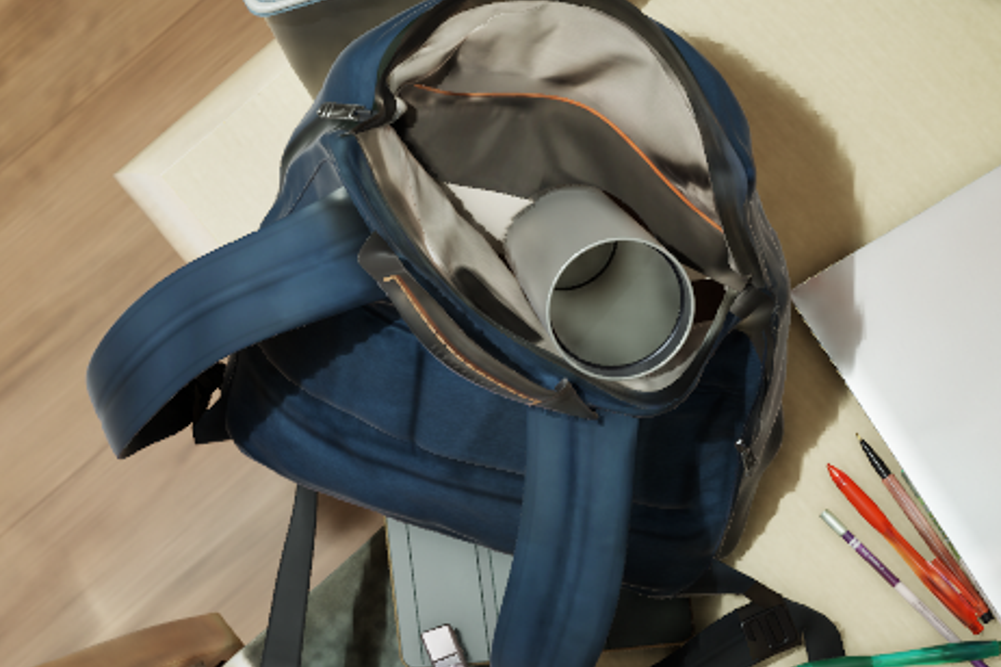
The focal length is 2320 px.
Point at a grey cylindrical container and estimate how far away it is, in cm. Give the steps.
Position in the image: (642, 319)
Edges: (546, 332), (646, 232)
Span in the image = sqrt((646 - 546)^2 + (332 - 232)^2) = 141 px
Physical span ≈ 7.7 cm
Distance from the camera = focal length * physical span / span in the image = 2320 * 7.7 / 141 = 126.7 cm
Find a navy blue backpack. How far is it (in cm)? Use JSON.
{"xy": [408, 193], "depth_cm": 130.3}
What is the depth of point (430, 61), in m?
1.331
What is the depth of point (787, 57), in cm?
159.9
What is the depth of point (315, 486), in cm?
155.3
